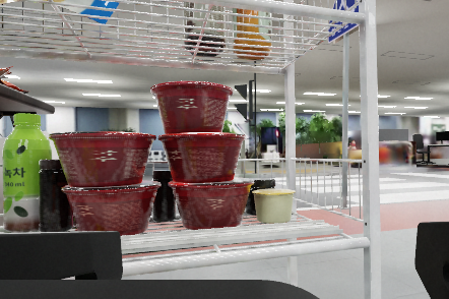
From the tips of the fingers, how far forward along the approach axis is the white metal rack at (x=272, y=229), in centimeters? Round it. 30 cm
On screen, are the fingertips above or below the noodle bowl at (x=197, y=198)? below
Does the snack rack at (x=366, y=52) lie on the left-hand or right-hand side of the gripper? right
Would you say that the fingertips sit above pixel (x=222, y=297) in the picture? yes
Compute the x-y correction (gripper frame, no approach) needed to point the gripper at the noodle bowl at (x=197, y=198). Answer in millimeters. left 88 mm, down 80 mm
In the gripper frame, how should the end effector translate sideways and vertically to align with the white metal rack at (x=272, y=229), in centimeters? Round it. right 1 cm, down 11 cm
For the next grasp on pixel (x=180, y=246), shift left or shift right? left
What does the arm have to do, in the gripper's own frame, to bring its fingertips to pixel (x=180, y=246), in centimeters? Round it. left 9 cm, down 11 cm, forward 25 cm
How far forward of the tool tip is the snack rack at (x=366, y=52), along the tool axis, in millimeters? 305 mm
